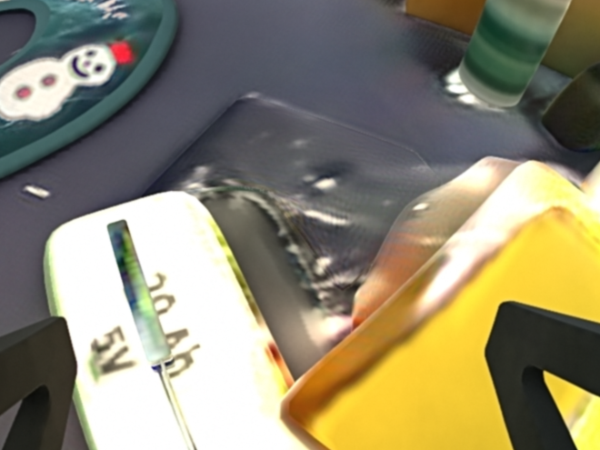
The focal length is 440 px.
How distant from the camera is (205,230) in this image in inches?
7.43

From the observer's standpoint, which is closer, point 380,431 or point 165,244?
point 380,431

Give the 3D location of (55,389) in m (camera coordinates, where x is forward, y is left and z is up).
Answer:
(0.070, 0.044, -0.031)

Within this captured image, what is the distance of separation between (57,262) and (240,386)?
0.304ft

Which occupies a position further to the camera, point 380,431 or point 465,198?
point 465,198

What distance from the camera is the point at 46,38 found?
27.0cm

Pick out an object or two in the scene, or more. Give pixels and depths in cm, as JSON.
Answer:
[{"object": "small water bottle", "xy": [528, 1], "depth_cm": 23.7}]

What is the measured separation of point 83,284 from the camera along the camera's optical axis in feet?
0.542

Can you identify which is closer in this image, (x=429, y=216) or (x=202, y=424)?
(x=202, y=424)

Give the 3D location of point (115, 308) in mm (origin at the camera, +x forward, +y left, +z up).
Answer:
(162, 72, -34)

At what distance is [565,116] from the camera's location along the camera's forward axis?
0.291 meters

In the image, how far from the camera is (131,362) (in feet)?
0.499

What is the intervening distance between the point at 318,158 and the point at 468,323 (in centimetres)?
12.6

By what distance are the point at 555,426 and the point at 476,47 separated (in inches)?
11.32

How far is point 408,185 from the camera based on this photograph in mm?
249

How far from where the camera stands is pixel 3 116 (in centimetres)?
22.7

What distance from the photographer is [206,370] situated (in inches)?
6.13

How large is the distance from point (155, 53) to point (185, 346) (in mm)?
208
